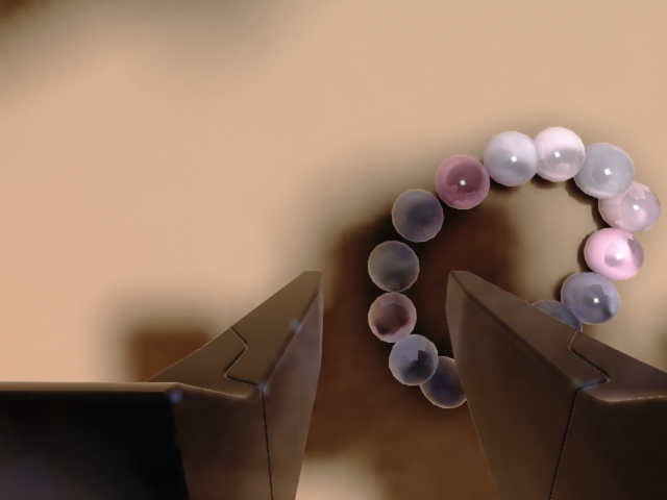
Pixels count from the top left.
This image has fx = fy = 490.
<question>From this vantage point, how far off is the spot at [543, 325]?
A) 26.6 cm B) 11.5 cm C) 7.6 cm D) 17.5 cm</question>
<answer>C</answer>
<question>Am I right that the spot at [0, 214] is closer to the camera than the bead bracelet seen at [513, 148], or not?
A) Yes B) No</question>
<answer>B</answer>
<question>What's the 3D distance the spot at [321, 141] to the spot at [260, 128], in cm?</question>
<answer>1.7 cm.</answer>
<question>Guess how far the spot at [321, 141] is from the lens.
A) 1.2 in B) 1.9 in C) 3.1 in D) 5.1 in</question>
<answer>D</answer>
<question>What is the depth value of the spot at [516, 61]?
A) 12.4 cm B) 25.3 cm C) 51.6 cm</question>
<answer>A</answer>
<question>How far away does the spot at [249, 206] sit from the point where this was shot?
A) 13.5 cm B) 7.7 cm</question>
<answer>A</answer>
